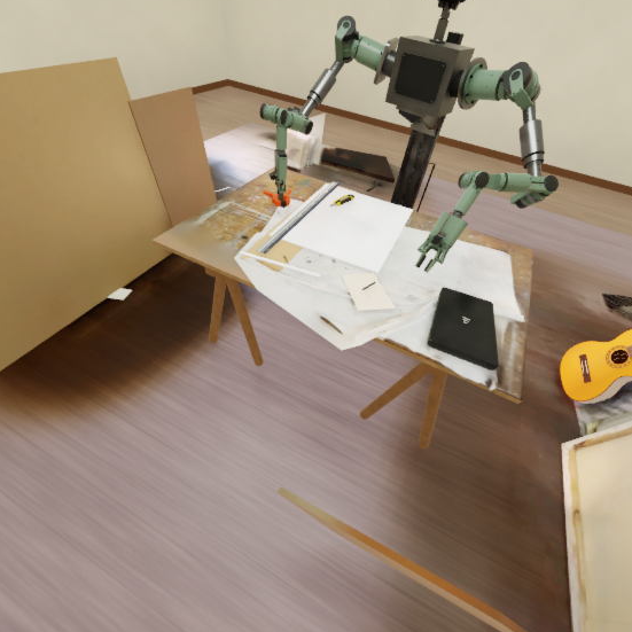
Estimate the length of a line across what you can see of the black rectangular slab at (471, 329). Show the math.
True size ≈ 22.2 cm
Endpoints: (433, 317), (496, 337)
Size in the image = √((496 − 433)² + (337 − 317)²) = 66 px
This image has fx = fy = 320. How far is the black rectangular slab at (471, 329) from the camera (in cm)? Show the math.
Depth = focal length × true size / size in the image = 320 × 22.2 / 66 = 107.6 cm
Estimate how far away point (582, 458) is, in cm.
161.3
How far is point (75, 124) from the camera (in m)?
1.646
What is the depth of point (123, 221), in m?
2.046
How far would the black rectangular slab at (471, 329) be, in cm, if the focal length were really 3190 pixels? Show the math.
Depth = focal length × true size / size in the image = 3190 × 22.2 / 66 = 1073.0 cm
